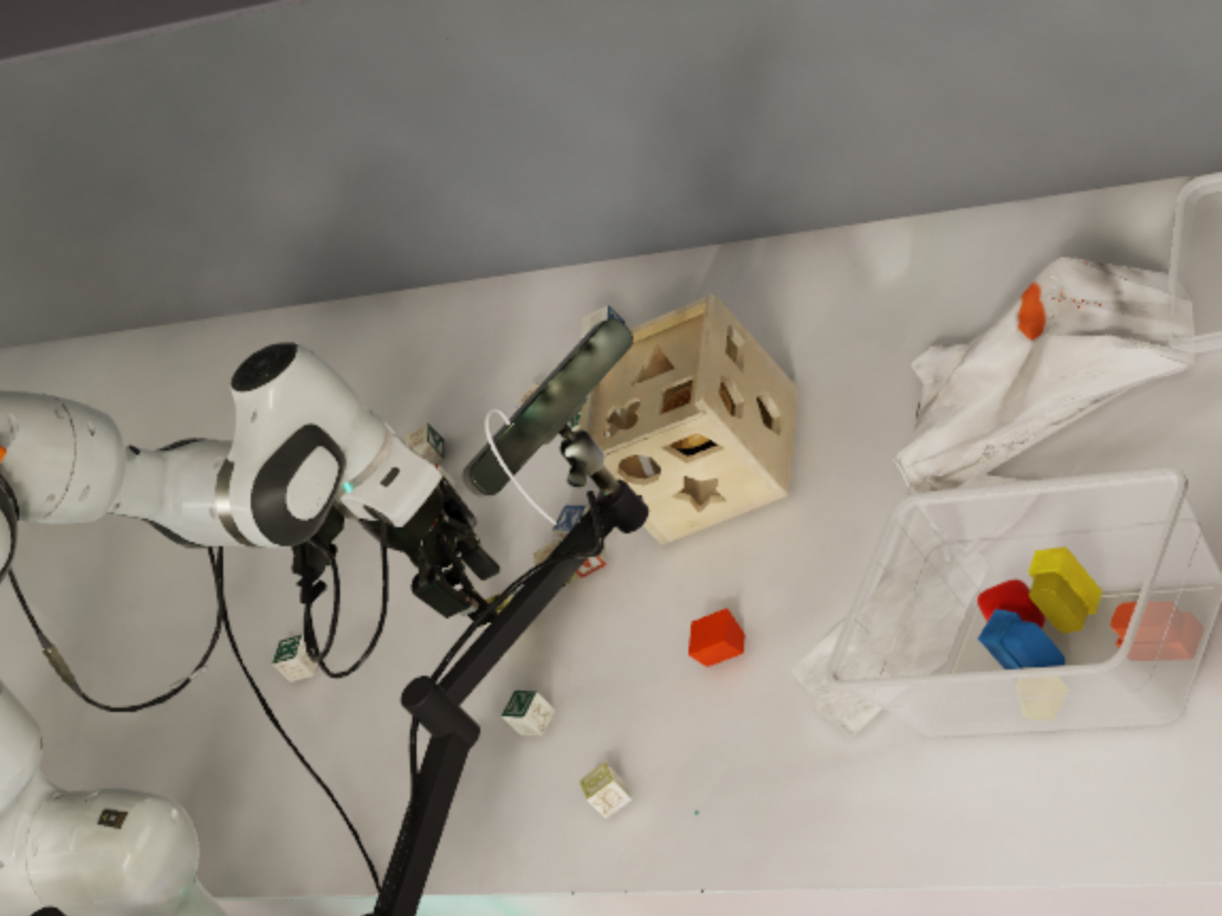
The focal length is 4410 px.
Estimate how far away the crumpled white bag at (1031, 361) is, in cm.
394.4
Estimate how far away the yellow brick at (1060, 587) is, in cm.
365.7
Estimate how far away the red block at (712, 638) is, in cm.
394.6
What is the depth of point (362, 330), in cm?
464.1
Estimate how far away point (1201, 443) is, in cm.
374.2
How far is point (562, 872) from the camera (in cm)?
389.2
